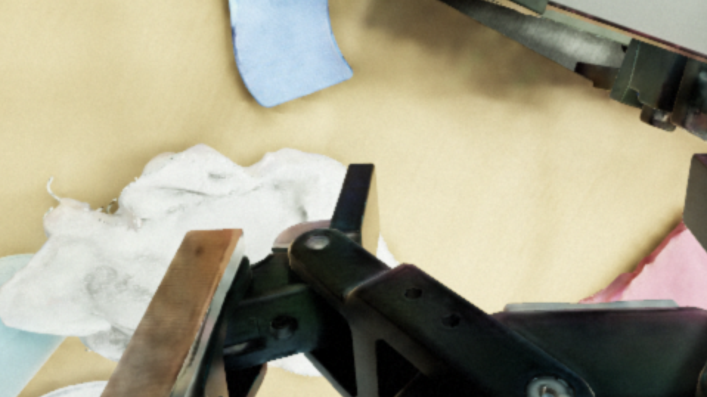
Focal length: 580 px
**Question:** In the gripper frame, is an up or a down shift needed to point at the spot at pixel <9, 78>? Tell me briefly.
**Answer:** Move down.

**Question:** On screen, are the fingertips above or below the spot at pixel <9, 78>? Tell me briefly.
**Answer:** In the 2D image, the fingertips are below the spot at pixel <9, 78>.

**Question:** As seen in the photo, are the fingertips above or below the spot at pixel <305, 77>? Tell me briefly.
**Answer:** In the photo, the fingertips are below the spot at pixel <305, 77>.

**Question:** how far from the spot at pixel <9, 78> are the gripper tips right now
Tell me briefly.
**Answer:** About 34.9 centimeters.

